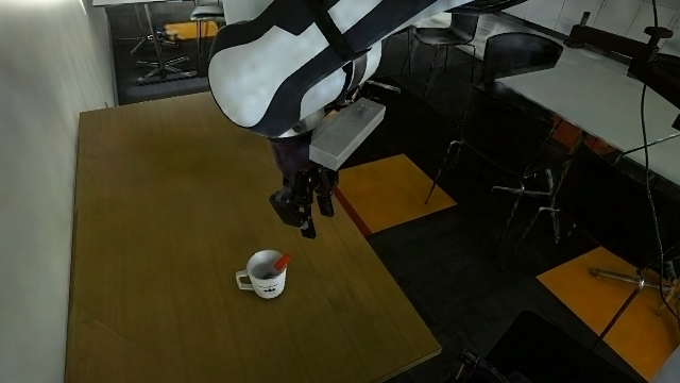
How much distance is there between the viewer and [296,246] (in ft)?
3.614

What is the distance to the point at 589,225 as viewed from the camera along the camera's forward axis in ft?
5.105

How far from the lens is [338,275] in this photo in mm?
1029

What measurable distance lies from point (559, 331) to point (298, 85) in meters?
0.707

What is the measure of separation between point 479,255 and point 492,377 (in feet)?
5.114

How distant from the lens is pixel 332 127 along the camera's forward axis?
46.0cm

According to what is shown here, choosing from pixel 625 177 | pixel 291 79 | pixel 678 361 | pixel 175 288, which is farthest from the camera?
pixel 625 177

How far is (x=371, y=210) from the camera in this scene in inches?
92.28

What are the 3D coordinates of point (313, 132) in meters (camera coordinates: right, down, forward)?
(-0.031, -0.071, 0.464)

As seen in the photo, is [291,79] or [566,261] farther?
[566,261]

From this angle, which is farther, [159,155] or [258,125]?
[159,155]

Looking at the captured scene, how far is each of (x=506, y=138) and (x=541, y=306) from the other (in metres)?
0.819

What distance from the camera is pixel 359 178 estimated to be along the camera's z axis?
2.586 m

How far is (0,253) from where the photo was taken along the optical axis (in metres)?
0.702

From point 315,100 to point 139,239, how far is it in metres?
0.958

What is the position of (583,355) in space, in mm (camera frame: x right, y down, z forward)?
(433, 292, 688)

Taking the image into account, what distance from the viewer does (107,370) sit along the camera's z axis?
81.7cm

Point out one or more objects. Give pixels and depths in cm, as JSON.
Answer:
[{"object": "white cup", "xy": [254, 263], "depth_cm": 96.0}, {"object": "white table", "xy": [587, 95], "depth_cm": 197.9}]
